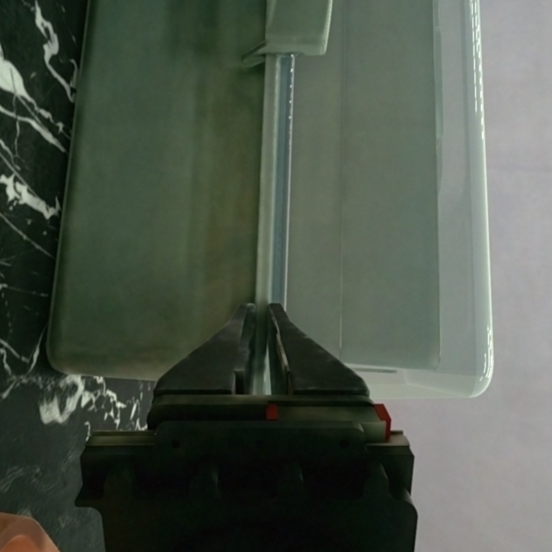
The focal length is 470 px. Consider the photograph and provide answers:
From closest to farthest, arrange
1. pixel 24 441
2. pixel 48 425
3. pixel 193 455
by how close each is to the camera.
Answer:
pixel 193 455 → pixel 24 441 → pixel 48 425

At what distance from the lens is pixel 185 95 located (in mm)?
240

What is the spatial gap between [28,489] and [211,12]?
25.7 cm

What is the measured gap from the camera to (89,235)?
9.19 inches

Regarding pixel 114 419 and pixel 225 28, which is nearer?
pixel 225 28

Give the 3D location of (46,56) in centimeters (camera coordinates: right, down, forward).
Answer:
(-11.3, -10.8, 22.8)

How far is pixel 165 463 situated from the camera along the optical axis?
11.2cm

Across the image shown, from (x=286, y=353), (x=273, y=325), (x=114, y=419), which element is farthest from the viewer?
(x=114, y=419)

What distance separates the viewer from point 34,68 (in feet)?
0.72

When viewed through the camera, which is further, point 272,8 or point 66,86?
point 66,86

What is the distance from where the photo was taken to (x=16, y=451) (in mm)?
211

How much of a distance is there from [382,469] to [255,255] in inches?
5.05

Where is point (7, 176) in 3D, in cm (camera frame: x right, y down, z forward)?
(-11.7, -4.3, 20.1)

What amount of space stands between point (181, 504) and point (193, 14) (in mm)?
239

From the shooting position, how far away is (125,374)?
227mm

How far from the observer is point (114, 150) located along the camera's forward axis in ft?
0.79

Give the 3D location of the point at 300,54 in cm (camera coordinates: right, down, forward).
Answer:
(1.1, -10.4, 22.3)

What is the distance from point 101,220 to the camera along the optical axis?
0.768 feet

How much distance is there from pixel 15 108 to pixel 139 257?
8.5 centimetres

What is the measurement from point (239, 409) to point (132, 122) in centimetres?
17.8

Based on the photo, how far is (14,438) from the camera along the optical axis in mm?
210

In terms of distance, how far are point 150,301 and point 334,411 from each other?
0.13 metres
